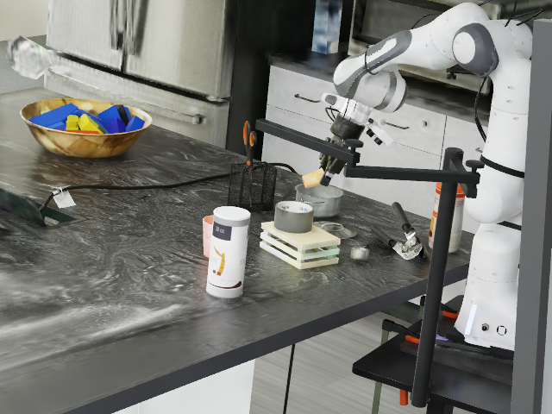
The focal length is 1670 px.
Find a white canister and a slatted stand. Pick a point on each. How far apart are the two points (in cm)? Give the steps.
White canister: pixel (220, 276), depth: about 349.5 cm
Slatted stand: pixel (320, 235), depth: about 377.3 cm
Offset across the image: about 23.2 cm
Depth offset = 377.3 - 349.5 = 27.8 cm
Straight-line distance = sqrt(offset across the image^2 + depth offset^2) = sqrt(23.2^2 + 27.8^2) = 36.2 cm
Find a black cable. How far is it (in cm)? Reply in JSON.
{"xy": [64, 198], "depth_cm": 397.4}
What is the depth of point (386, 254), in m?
3.880
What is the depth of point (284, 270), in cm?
370.7
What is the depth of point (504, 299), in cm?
371.2
